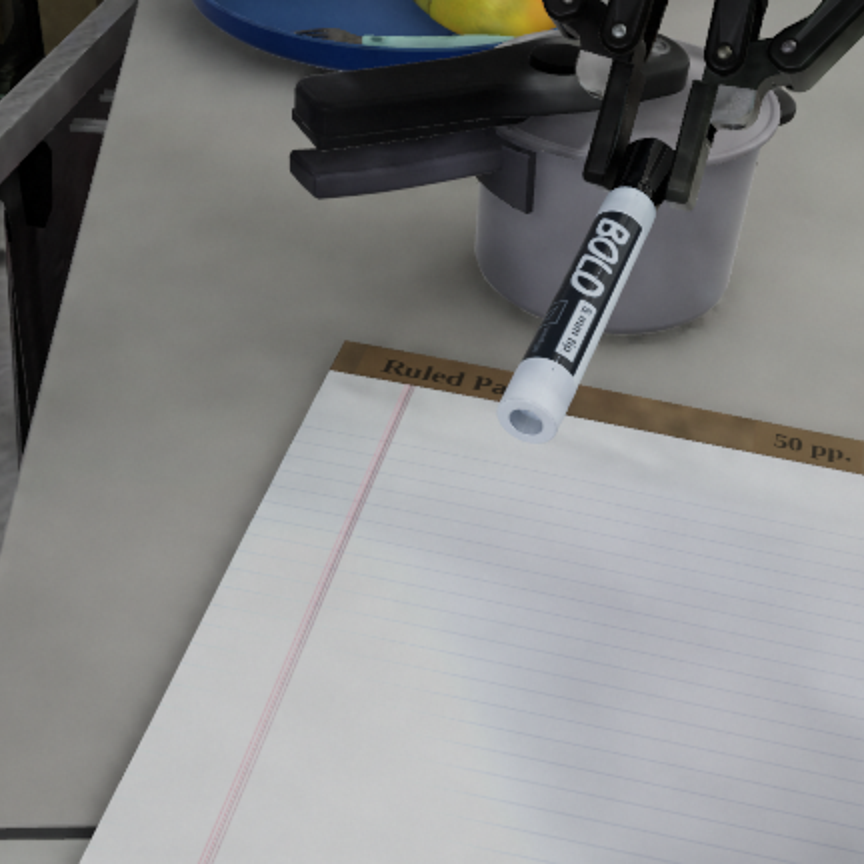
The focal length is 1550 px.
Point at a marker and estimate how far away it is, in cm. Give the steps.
Pixel: (621, 225)
Edges: (552, 301), (604, 327)
Span in pixels = √((604 - 552)² + (327 - 301)²) = 58 px
Real span ≈ 1.6 cm
Depth = focal length · real span / span in pixels = 1550 · 1.6 / 58 = 42.8 cm
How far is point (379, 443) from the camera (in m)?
0.575
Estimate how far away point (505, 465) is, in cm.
57.2
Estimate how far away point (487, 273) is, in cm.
67.3
